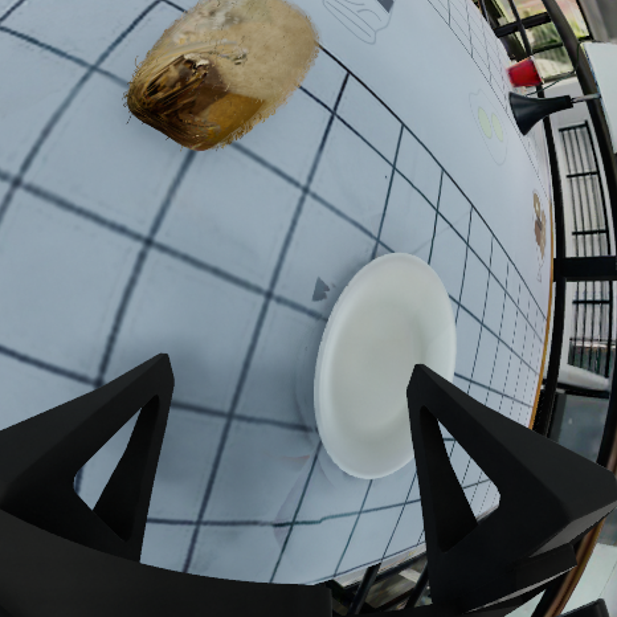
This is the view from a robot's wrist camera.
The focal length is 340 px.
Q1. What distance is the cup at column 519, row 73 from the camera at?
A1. approximately 49.8 cm

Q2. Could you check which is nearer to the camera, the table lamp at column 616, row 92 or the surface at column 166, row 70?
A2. the surface at column 166, row 70

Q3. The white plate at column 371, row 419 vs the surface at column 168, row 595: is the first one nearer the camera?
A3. no

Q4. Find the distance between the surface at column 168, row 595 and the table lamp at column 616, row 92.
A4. approximately 70.1 cm

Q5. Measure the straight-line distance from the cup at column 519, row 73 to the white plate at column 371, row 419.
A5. approximately 76.0 cm

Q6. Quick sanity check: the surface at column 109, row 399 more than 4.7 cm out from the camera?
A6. yes

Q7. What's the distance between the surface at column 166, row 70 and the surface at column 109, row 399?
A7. approximately 12.7 cm

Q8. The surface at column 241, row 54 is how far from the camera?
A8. approximately 11.5 cm

